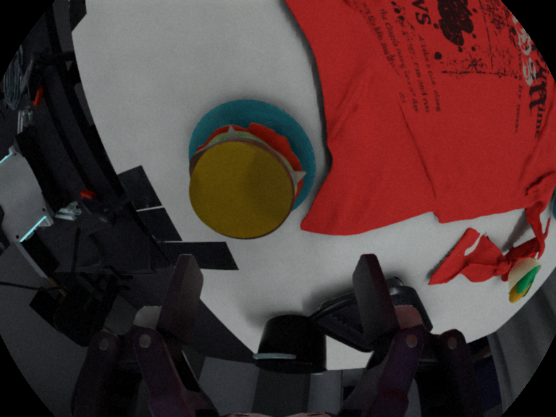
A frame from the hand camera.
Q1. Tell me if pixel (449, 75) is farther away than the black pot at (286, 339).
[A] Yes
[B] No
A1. B

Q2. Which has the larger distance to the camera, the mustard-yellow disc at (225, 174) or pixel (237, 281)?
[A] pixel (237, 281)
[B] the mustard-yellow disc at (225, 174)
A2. A

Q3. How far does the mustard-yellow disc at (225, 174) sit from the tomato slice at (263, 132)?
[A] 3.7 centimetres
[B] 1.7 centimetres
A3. A

